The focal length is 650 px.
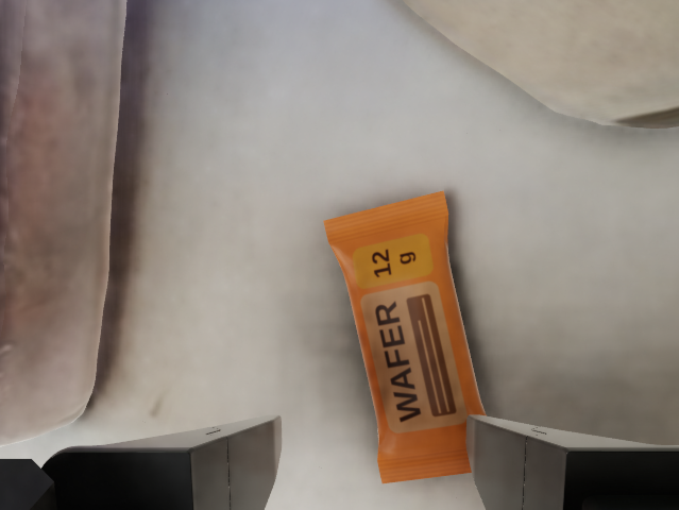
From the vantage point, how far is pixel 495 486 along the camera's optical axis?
16.0cm

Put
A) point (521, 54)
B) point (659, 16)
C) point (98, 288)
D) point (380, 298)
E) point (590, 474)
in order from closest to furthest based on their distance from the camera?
point (590, 474) → point (659, 16) → point (521, 54) → point (380, 298) → point (98, 288)

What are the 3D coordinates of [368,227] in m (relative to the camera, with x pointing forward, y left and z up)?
(0.224, -0.010, 0.009)

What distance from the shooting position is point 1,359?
0.226 metres

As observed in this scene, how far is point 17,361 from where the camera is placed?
0.756 ft

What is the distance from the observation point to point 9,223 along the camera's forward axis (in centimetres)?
21.6

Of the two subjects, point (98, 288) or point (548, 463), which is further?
point (98, 288)

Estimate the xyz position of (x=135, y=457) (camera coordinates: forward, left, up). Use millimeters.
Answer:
(122, 38, -38)

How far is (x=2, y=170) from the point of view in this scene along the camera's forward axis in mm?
216

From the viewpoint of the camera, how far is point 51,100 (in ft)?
0.730

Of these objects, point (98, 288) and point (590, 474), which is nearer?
point (590, 474)

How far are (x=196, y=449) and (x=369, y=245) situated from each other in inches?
4.38

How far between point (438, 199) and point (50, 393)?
0.531 feet

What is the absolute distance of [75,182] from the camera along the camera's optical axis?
0.233 metres

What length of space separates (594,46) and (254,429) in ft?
0.457

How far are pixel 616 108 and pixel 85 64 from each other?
0.177 metres

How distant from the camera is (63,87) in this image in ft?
0.738

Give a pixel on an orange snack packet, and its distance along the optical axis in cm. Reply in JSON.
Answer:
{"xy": [423, 369], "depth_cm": 21.2}
